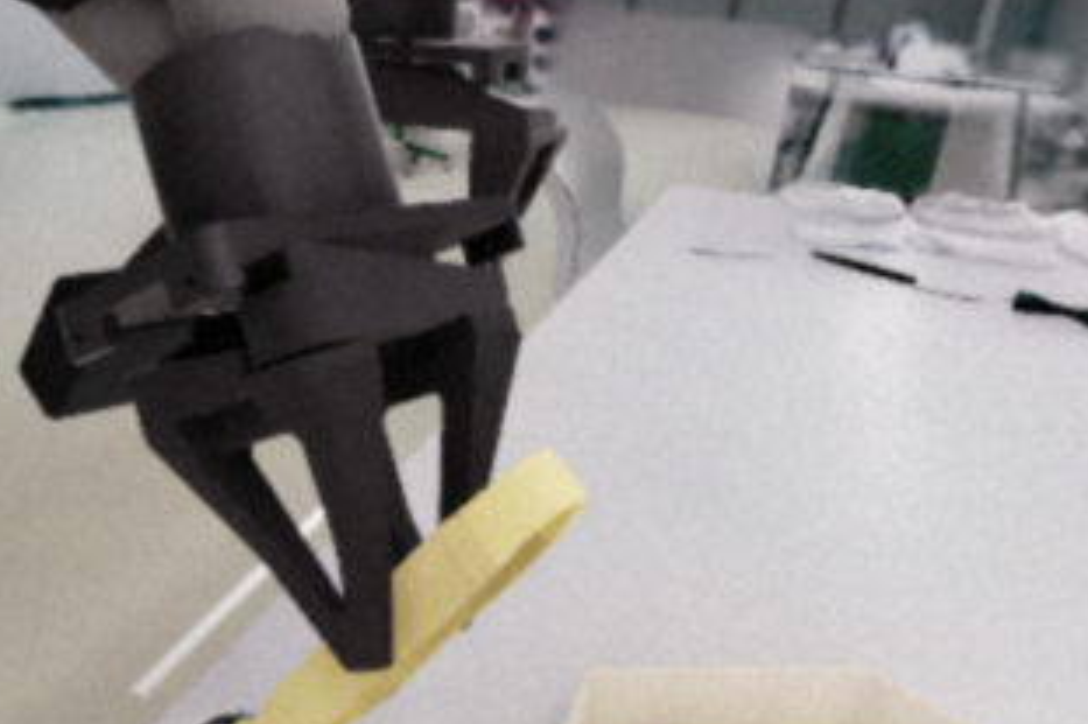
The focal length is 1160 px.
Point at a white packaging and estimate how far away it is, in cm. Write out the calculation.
Position in the image: (830, 194)
Endpoints: (776, 192), (905, 212)
Size in pixels = sqrt((905 - 776)^2 + (212 - 192)^2) = 131 px
True size: about 17.5 cm
Distance from the camera = focal length * true size / size in pixels = 1160 * 17.5 / 131 = 155.0 cm
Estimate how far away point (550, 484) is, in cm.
24.0
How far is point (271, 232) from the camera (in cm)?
23.4
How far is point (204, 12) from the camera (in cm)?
25.5
